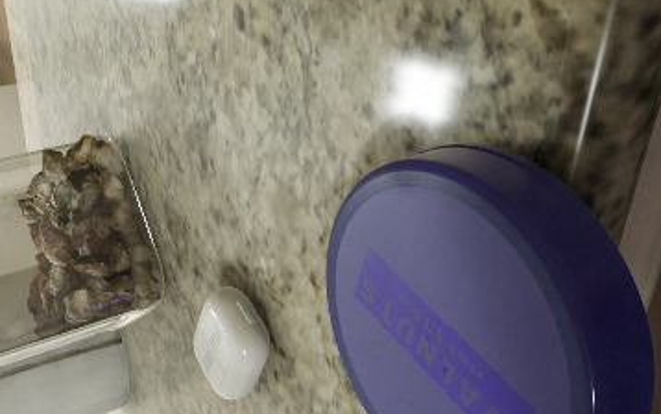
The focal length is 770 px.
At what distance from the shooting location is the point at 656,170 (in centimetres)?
27.3

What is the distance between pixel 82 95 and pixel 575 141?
0.386 meters

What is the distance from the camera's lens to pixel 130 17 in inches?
16.58

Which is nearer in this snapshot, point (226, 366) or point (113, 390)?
point (226, 366)

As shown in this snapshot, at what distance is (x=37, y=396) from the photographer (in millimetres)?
545

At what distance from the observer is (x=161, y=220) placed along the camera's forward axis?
45.6 centimetres

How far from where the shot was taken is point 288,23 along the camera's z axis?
11.89 inches

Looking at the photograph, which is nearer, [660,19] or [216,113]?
[660,19]

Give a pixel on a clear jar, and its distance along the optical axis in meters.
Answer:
[17, 233], 0.424 meters

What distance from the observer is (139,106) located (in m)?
0.441

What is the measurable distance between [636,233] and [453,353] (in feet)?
0.301

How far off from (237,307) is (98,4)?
0.683ft

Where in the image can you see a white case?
[229,352]

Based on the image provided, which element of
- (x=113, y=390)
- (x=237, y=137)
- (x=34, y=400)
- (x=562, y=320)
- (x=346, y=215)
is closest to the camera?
(x=562, y=320)

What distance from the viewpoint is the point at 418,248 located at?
23.6 cm

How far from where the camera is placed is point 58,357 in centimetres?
55.4

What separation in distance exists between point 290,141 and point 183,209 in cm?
12.6

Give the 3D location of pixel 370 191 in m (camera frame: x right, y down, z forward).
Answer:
(0.012, -0.005, 0.248)

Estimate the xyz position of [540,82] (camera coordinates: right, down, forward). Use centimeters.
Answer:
(5.5, -3.3, 21.6)
